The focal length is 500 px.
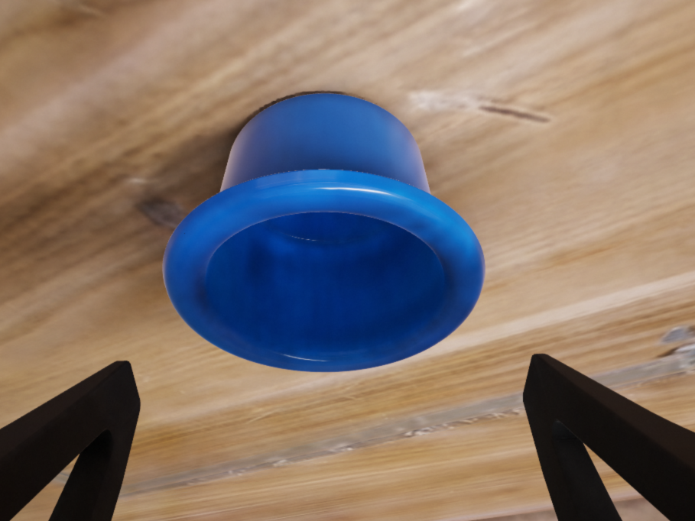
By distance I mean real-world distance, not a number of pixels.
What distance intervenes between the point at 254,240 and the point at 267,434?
201 mm

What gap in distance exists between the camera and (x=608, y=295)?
0.683 feet

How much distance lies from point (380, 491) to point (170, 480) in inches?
6.72

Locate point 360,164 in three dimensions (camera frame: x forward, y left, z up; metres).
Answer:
(0.110, -0.003, 0.021)

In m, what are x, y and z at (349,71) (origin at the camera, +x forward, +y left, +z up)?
(0.128, 0.000, 0.049)

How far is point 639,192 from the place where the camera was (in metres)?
0.164

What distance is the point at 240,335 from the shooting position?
5.35 inches

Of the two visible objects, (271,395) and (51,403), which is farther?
(271,395)

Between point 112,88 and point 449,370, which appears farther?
point 449,370

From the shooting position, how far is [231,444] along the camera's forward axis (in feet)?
1.083

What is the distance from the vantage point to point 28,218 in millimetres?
166

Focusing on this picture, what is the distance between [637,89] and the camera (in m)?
0.134

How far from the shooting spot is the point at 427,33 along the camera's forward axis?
0.396 feet

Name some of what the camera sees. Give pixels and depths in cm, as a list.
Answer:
- blue container (341,270): 16.4 cm

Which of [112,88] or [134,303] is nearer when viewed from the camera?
[112,88]

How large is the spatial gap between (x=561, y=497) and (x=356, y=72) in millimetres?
108

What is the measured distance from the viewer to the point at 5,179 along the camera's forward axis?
152mm

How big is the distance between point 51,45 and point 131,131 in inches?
1.11
